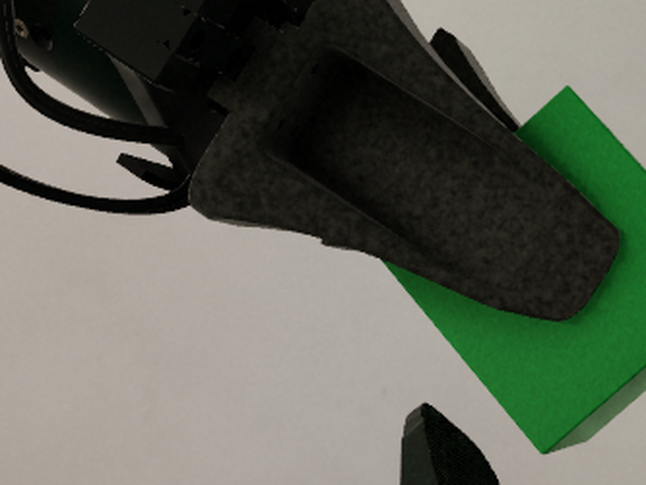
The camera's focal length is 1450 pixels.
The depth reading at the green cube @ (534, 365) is 0.265 metres.
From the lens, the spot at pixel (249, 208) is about 0.266 metres away.
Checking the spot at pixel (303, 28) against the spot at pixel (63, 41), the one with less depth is the spot at pixel (303, 28).
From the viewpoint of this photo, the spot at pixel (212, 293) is 0.654 metres away.
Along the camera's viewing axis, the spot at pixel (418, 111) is 0.271 metres out.
